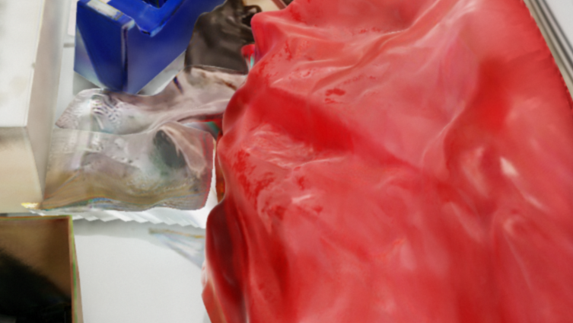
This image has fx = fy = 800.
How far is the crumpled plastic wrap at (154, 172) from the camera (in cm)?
62.4
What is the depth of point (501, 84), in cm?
44.6
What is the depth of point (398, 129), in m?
0.48
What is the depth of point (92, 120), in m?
0.66
